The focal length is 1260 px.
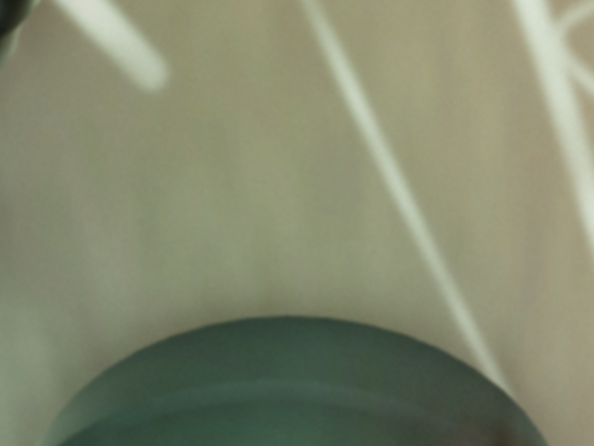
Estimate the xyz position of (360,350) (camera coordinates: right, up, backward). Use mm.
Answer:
(6, -12, -123)

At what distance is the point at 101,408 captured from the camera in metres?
0.122

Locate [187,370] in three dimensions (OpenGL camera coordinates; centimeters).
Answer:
(-1.0, -1.4, -12.1)

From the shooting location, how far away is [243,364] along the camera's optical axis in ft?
0.393

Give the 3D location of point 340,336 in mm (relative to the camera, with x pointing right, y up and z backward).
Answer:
(4, -11, -125)

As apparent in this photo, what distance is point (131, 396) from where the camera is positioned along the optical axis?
12.1cm

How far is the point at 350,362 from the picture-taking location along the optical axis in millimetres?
121

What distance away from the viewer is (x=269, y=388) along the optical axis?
11.7cm

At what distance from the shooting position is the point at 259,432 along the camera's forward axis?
4.43 inches

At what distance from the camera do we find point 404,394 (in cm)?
11.9

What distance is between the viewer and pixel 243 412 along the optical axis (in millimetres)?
115

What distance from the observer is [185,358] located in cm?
12.3
